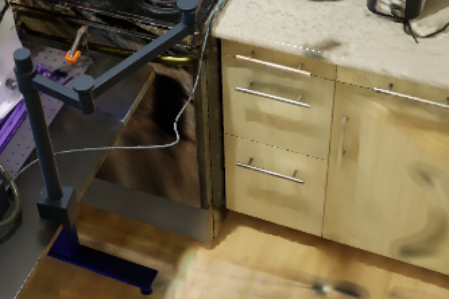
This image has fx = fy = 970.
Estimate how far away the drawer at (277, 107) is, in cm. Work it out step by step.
Physical size: about 30.7 cm
Endpoints: (222, 96), (332, 119)
Size in the image = sqrt((332 - 222)^2 + (119 - 96)^2) = 112 px
Depth = focal length * physical size / size in the image = 970 * 30.7 / 112 = 265.9 cm
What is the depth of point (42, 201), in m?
2.074
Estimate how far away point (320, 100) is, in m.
2.511
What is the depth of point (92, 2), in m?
2.525
